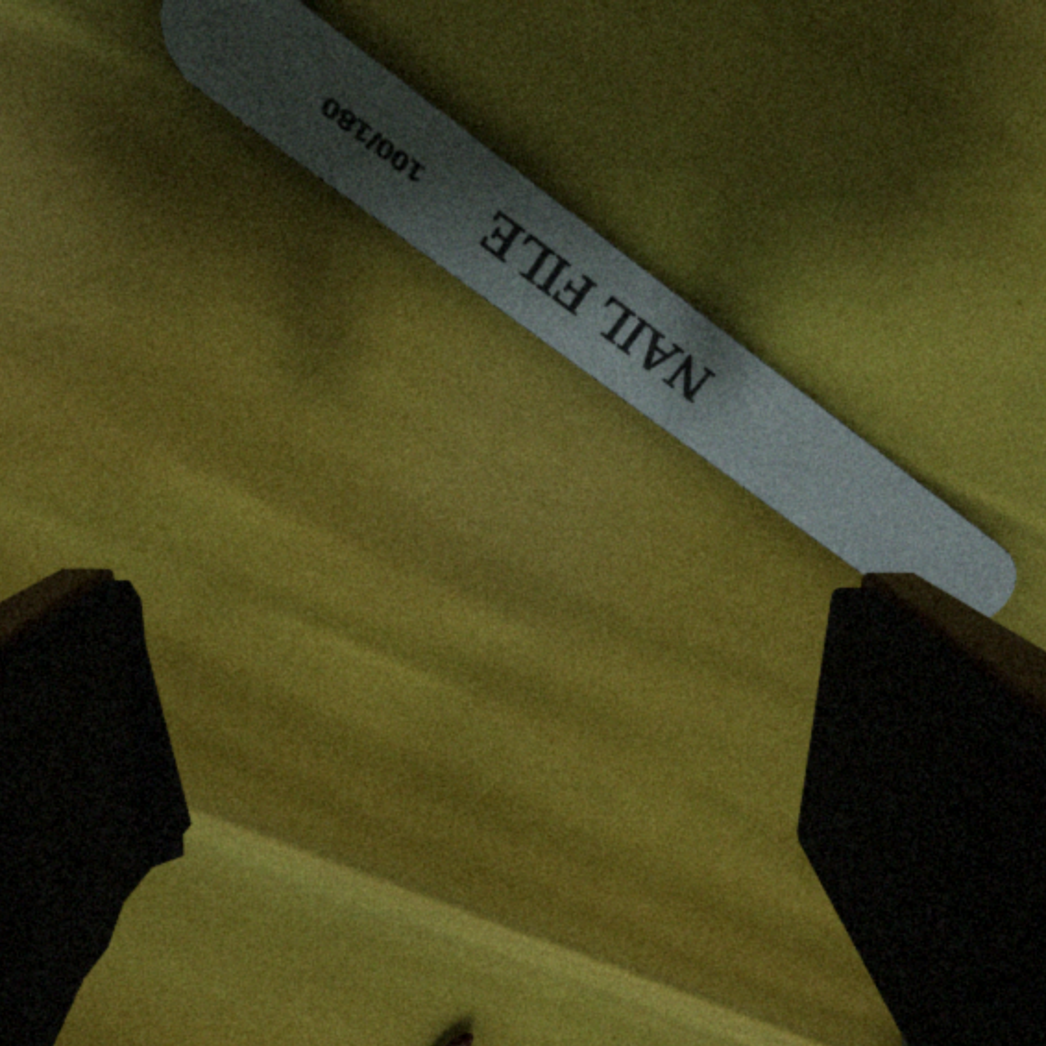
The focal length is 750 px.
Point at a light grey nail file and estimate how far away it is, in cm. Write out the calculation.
Pixel: (662, 339)
Endpoints: (550, 347), (620, 250)
Apparent span = sqrt((620 - 550)^2 + (347 - 250)^2) = 120 px
True span ≈ 1.9 cm
Distance from the camera = focal length * true span / apparent span = 750 * 1.9 / 120 = 11.9 cm
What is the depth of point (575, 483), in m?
0.143
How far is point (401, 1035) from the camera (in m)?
0.207
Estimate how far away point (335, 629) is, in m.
0.158
